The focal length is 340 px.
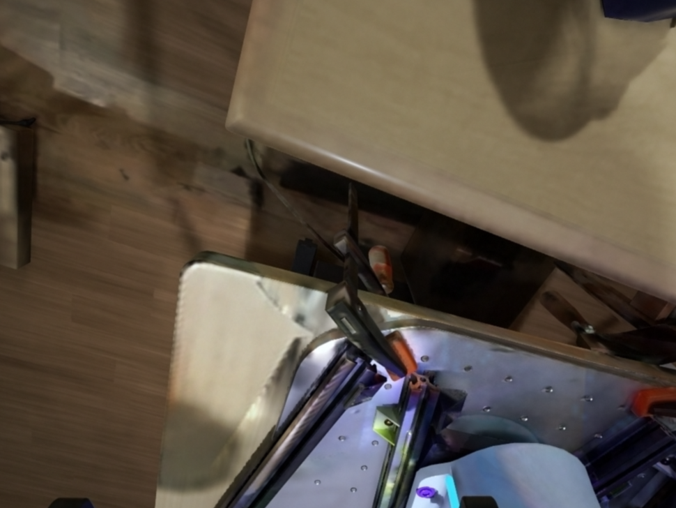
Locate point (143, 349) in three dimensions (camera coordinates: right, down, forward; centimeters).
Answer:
(-73.0, 35.9, 127.2)

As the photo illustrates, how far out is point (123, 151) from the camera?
3.182 ft

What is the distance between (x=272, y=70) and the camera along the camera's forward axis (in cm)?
20.1

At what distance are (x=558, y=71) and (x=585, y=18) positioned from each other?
0.090 feet

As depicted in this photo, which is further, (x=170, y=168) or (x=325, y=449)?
(x=170, y=168)

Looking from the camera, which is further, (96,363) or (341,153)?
(96,363)

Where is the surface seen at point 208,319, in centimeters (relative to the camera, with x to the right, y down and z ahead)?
(-11.4, 5.8, 29.8)

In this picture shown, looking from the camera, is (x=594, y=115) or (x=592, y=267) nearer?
(x=594, y=115)

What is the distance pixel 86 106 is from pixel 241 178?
0.445 meters

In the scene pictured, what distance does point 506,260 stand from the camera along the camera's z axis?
71.0 centimetres

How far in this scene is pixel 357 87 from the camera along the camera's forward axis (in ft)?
0.669

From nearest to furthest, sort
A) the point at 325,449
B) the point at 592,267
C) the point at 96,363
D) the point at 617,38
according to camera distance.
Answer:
the point at 617,38 < the point at 592,267 < the point at 325,449 < the point at 96,363

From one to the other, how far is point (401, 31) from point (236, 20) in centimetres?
83.4

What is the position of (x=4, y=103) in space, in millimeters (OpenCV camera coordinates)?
(-905, -408, 924)

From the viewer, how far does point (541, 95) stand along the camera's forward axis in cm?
20.4

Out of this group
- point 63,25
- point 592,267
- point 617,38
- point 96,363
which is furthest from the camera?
point 96,363

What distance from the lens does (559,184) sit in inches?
8.88

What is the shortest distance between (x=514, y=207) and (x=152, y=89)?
39.24 inches

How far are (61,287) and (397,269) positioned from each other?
1.147m

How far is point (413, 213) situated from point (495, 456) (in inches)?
31.75

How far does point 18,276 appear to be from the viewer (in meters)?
1.150

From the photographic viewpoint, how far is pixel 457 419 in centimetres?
32.8

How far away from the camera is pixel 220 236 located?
3.523ft
